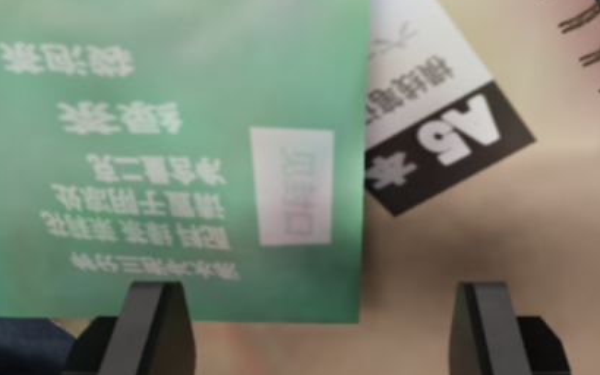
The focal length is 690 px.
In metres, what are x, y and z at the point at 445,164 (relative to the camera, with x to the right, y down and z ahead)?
(0.030, -0.005, 0.140)

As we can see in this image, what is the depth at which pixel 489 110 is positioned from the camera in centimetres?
13.2

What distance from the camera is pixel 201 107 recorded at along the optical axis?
126mm

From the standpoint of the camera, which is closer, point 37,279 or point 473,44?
point 473,44

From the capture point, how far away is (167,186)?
13.7cm

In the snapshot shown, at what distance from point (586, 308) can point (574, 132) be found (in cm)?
5.2

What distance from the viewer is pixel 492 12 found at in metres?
0.120

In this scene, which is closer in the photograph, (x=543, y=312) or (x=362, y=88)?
(x=362, y=88)

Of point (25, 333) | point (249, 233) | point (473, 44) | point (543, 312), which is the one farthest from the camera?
point (25, 333)

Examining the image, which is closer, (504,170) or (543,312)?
(504,170)

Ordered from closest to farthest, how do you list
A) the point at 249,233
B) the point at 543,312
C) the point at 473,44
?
1. the point at 473,44
2. the point at 249,233
3. the point at 543,312

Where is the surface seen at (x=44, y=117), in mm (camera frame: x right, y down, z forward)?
(-46, -13, 130)

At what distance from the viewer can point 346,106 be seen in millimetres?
127

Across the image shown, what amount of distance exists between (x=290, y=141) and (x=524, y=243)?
60 millimetres

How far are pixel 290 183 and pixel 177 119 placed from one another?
0.025 metres

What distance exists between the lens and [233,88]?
0.408ft

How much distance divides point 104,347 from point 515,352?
58 millimetres

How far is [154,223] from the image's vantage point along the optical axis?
14.3 cm

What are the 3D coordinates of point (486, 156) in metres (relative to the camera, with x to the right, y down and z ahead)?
(0.038, -0.006, 0.138)

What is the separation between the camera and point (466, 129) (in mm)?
135

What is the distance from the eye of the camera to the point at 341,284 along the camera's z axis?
0.506 ft

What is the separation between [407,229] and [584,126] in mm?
42

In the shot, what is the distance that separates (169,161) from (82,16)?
30mm
